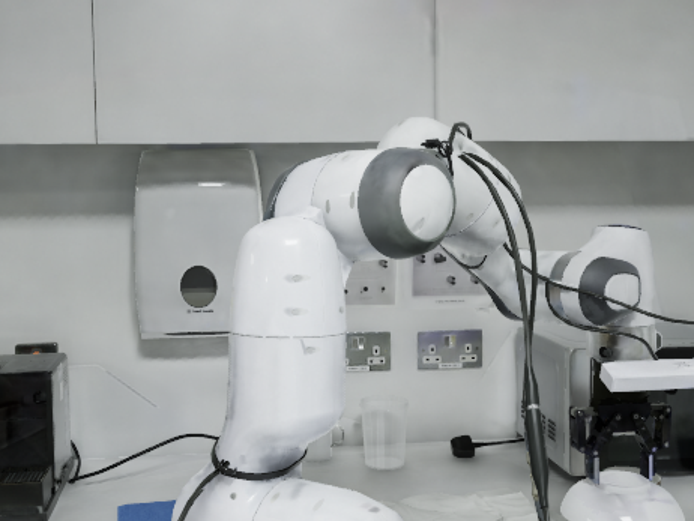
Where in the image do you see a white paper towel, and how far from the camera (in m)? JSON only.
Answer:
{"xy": [511, 505], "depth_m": 1.381}

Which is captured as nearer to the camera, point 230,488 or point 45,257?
point 230,488

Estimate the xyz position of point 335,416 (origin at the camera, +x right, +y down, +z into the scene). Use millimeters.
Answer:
(-10, 142, 743)

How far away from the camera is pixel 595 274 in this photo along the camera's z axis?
3.322ft

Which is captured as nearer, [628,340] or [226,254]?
[628,340]

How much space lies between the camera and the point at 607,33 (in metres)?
1.506

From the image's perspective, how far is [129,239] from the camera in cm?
168.7

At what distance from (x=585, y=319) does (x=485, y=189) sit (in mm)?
264

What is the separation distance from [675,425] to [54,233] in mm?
1274

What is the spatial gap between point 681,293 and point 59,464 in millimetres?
1372

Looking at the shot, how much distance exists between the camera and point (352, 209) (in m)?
0.745

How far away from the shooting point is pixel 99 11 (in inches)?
54.17

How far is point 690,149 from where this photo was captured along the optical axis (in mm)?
1852

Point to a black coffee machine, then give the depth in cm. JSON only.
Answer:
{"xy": [21, 416], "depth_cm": 141.1}

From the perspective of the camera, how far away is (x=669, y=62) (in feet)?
5.008

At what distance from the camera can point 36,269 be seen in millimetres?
1664

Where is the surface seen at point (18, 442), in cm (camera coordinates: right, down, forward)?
(-57.4, 31.8, 141.3)

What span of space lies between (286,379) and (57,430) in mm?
916

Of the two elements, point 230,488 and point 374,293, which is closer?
point 230,488
